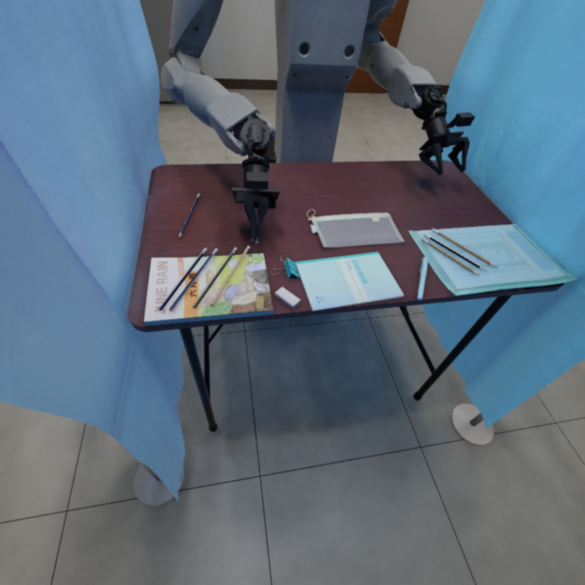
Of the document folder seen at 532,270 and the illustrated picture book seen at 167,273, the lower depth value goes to the illustrated picture book.
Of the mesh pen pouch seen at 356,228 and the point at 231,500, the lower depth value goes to the mesh pen pouch seen at 356,228.
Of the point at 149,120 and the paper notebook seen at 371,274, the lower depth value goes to the paper notebook seen at 371,274.
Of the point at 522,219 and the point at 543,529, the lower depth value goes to the point at 522,219.
